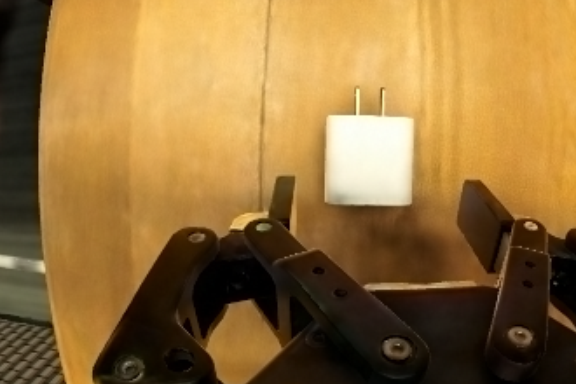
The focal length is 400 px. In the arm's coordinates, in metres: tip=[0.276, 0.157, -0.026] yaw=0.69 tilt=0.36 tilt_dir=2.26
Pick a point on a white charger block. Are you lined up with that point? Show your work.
White charger block: at (356, 170)
Where the gripper would land: (370, 187)
Offset right in the image ≈ -0.006 m
Offset up in the image ≈ 0.008 m
Image right, in the arm's axes = (cos(yaw), sin(yaw)) = (cos(0.69), sin(0.69)) = (0.771, 0.637)
Image up, in the arm's axes = (-sin(yaw), cos(yaw)) = (-0.637, 0.771)
Move = offset right × image right + offset up × image up = -0.006 × (0.771, 0.637) + 0.008 × (-0.637, 0.771) = (-0.010, 0.002) m
Target = tip + move = (0.276, 0.157) + (-0.010, 0.002) = (0.266, 0.159) m
Distance to move = √((-0.010)² + 0.002²) = 0.010 m
Lined up (within 0.02 m)? 0.010 < 0.02, so yes
